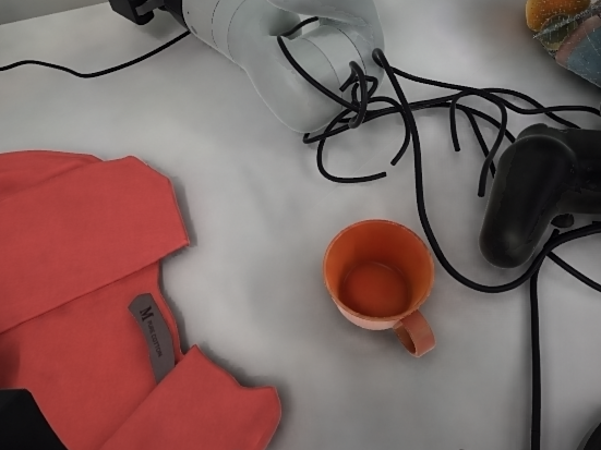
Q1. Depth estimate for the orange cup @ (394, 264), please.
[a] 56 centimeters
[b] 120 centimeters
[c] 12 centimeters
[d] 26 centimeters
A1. [d] 26 centimeters

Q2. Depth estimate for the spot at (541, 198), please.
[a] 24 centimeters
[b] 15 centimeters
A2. [a] 24 centimeters

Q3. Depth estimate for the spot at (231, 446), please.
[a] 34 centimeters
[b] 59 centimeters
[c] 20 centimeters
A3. [c] 20 centimeters

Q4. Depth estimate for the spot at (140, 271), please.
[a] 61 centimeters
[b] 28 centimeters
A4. [b] 28 centimeters

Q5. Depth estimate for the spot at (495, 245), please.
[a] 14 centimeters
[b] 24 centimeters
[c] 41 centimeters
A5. [b] 24 centimeters

